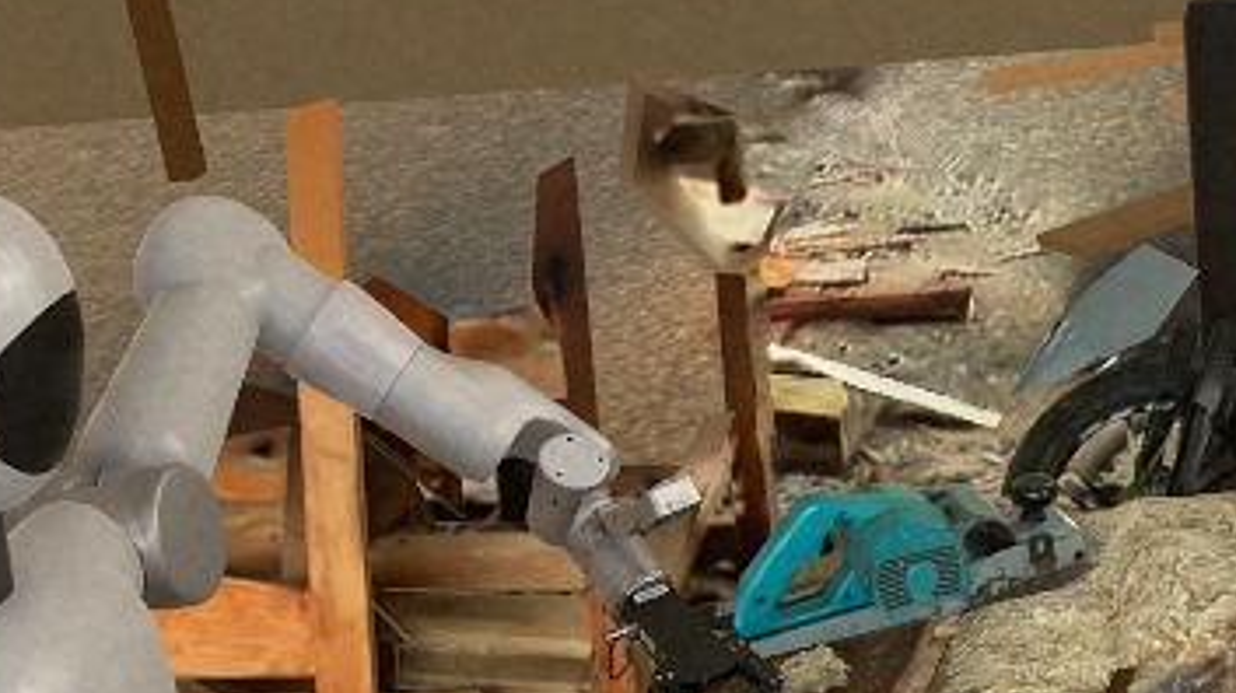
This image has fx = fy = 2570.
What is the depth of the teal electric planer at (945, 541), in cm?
265.4
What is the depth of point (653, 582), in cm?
207.2
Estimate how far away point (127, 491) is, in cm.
185.0
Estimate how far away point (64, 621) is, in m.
1.677
